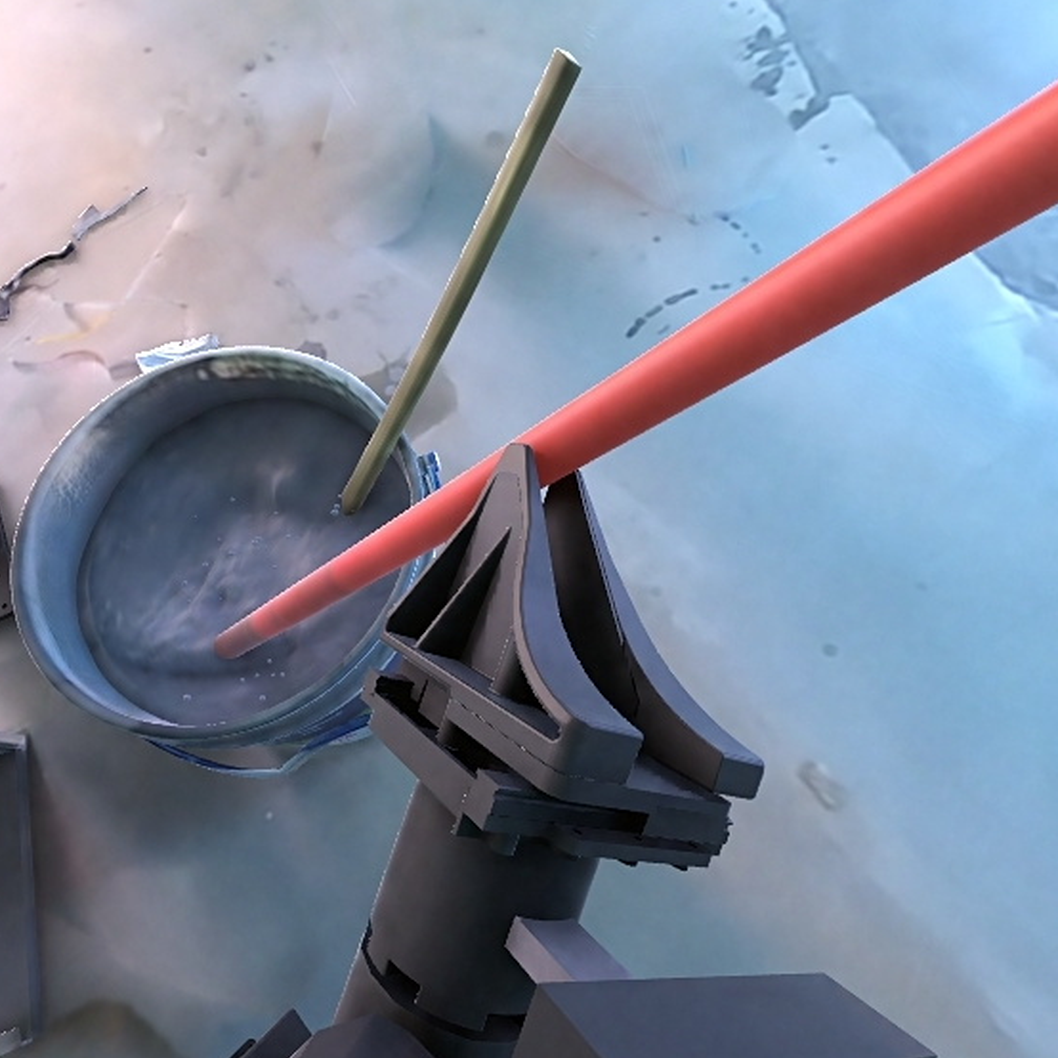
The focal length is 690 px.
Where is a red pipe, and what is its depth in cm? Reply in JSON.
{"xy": [759, 333], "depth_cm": 17.2}
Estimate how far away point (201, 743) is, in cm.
45.9
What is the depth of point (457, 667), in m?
0.202
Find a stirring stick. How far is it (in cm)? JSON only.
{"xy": [526, 140], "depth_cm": 32.6}
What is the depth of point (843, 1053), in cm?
13.0
